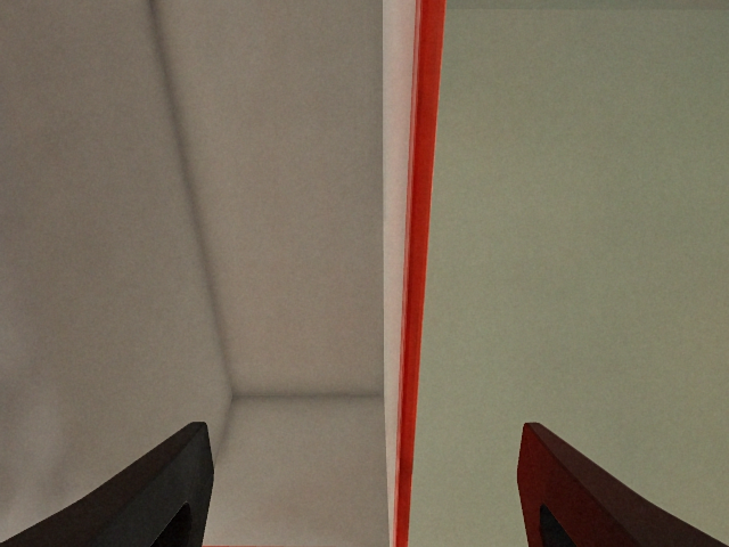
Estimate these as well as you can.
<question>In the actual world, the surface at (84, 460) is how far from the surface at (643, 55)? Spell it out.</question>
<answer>One thousand three hundred forty-eight millimetres.</answer>
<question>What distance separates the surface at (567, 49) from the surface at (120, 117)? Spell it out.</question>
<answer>One thousand two hundred three millimetres.</answer>
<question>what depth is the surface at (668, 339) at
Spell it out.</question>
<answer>One thousand one hundred seventy-seven millimetres.</answer>
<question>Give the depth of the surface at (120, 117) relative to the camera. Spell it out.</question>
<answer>Two hundred forty-two millimetres.</answer>
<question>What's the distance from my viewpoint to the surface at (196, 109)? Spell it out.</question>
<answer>Three hundred eight millimetres.</answer>
